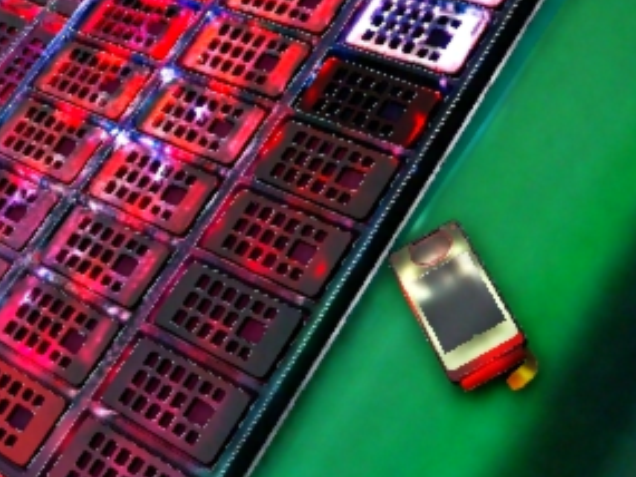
The camera is separated from the keypad housing @ [277, 81] by 33.4 in.
Seen from the camera, of the spot at [498, 442] and the spot at [244, 248] the further one is the spot at [244, 248].
The distance between the lens and the spot at [478, 395] is 26.9 in.
From the lens, the spot at [266, 368] is about 28.7 in away.
The distance between the camera and the spot at [382, 112] comes out to 31.6 in.
